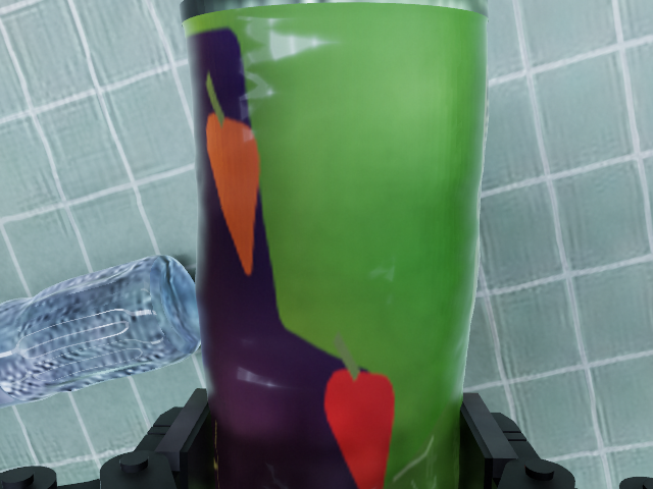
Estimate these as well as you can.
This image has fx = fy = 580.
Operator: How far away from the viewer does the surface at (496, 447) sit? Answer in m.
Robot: 0.12 m.
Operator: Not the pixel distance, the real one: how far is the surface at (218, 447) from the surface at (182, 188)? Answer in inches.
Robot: 7 in.
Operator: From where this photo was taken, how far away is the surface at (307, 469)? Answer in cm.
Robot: 12 cm.
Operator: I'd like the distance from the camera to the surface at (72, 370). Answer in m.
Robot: 0.26 m.
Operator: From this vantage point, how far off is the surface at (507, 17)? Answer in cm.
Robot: 24 cm.
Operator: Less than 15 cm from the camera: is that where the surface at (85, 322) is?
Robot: No.
